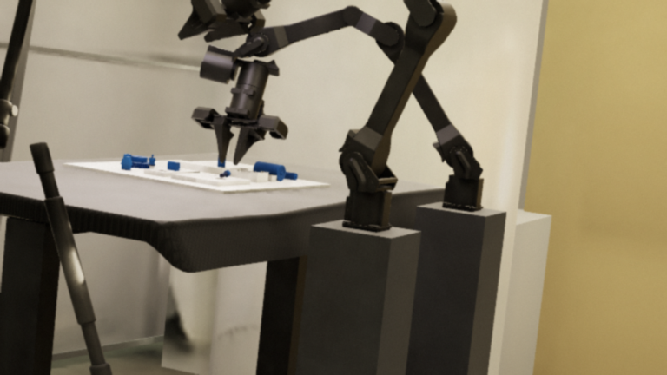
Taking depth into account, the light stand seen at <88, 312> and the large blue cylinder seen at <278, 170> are 84 cm apart.
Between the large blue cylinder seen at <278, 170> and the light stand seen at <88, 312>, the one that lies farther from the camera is the large blue cylinder.
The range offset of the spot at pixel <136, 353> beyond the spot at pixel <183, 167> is 162 cm.
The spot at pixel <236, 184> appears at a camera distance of 276 cm.
